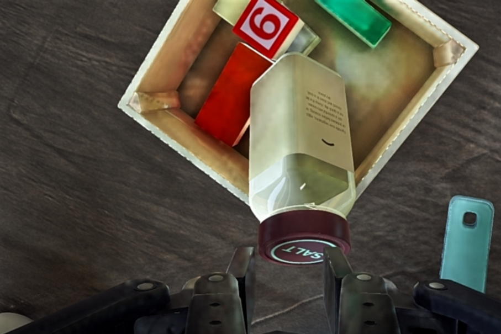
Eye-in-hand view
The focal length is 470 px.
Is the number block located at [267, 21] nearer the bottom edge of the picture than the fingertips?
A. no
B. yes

A

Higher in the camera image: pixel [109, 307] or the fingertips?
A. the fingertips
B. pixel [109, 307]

A

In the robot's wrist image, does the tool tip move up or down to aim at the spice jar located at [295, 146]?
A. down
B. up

B

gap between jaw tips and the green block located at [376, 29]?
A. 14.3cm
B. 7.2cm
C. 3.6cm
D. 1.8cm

A

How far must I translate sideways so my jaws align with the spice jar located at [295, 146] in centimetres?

0.4cm right.

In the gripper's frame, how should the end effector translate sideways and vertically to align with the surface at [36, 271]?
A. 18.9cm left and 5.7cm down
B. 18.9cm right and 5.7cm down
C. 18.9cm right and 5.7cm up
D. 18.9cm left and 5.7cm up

A

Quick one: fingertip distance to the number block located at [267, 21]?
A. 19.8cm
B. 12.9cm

B

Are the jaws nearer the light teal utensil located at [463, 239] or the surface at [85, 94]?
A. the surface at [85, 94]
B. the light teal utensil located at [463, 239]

B

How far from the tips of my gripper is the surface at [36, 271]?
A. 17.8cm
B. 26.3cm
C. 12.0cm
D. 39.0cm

B

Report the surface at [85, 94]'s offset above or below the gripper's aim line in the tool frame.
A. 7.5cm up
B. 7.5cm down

A

